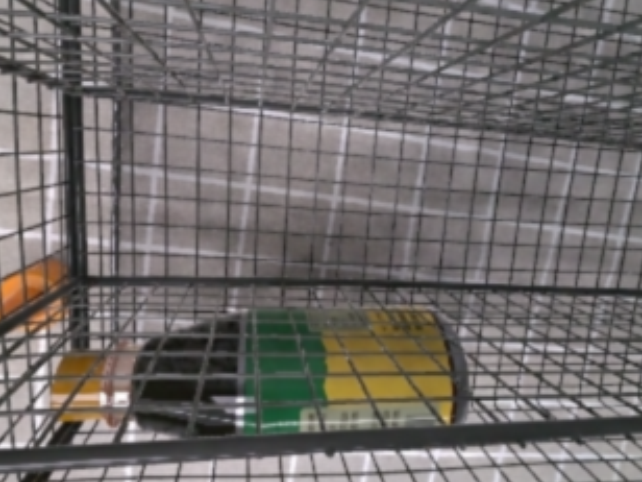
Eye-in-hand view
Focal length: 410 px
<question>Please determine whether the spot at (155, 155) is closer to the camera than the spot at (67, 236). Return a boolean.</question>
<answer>False</answer>
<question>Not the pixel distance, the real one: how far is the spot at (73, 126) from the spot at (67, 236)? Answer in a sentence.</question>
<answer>From the spot at (73, 126) to the spot at (67, 236) it is 44 mm.</answer>
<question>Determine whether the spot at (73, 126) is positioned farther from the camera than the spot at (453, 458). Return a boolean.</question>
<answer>False</answer>
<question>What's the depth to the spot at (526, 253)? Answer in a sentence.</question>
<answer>The camera's distance to the spot at (526, 253) comes out to 250 mm.</answer>
